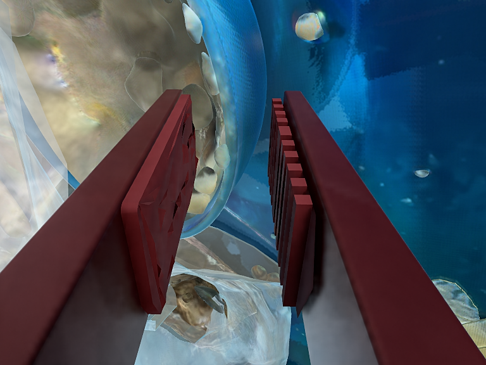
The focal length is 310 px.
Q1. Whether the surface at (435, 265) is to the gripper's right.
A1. yep

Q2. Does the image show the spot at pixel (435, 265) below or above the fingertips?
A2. below

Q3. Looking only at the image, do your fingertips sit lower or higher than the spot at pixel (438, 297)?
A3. higher

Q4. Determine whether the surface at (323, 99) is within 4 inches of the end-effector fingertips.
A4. yep

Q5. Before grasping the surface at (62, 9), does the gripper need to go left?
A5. yep

